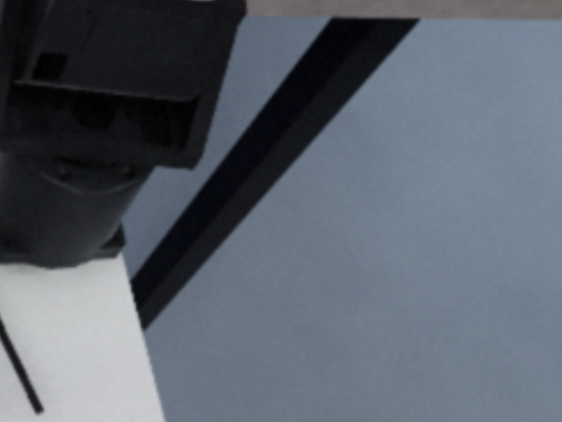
<question>Estimate the distance that separates the spot at 275,411 and the spot at 35,148. Give it in centimeters. Roughly is fine. Spell it out.</question>
<answer>one hundred one centimetres</answer>
<question>Can you tell how far the spot at 277,358 is from the camera (centimeters)? Roughly is fine. Spell it out.</question>
<answer>one hundred thirty-four centimetres</answer>
<question>What's the distance between the spot at 277,358 and the spot at 196,321 (centimeters)? Roughly is fine. Spell it out.</question>
<answer>twelve centimetres</answer>
<question>Would the spot at 284,367 be farther from the viewpoint than the spot at 344,118?</question>
<answer>no</answer>
